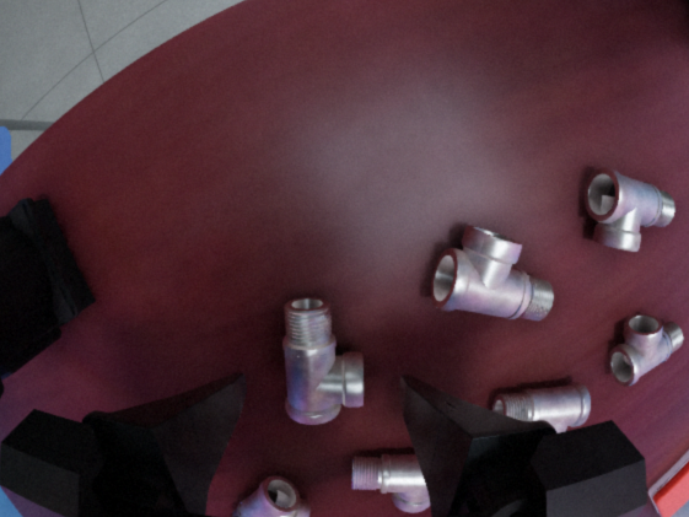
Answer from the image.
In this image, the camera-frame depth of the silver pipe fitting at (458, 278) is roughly 13.1 cm.
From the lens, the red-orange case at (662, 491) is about 20.6 cm away.
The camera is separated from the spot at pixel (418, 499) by 16.6 cm.
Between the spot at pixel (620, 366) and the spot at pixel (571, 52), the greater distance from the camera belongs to the spot at pixel (620, 366).
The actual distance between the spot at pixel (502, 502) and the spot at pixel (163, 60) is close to 19.9 cm.
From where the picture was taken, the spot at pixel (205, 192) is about 14.6 cm away.
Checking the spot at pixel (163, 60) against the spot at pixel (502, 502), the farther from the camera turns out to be the spot at pixel (163, 60).
